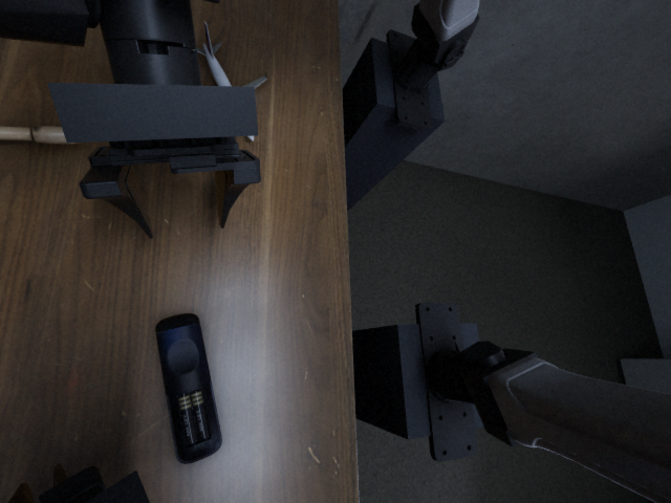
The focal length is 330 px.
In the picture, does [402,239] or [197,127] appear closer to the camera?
[197,127]

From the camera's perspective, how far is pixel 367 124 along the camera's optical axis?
60.0cm

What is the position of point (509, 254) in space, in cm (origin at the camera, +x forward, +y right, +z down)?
(182.8, 96.0, 1.4)

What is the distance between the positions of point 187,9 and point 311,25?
38.7 centimetres

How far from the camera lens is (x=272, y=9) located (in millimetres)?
515

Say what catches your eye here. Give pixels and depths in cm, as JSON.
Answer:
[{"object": "remote control", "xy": [184, 327], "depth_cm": 33.0}, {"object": "white toy airplane", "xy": [211, 62], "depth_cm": 42.4}, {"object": "battery", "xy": [185, 401], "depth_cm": 31.5}]

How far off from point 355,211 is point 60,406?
51.74 inches

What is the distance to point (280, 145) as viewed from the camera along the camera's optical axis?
1.490 ft

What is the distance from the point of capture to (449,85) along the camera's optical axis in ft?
4.088

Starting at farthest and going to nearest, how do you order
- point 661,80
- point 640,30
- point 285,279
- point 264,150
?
point 661,80 > point 640,30 > point 264,150 > point 285,279

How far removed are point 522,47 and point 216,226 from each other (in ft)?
4.028

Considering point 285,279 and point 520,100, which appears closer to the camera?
point 285,279

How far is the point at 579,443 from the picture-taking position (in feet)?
0.739

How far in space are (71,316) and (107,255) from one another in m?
0.066

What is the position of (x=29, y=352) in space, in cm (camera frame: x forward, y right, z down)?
(29.7, -27.4, 9.1)

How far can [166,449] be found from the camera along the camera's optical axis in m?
0.315

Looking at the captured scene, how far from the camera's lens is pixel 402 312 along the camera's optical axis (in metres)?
1.467

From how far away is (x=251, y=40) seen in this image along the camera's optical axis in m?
0.484
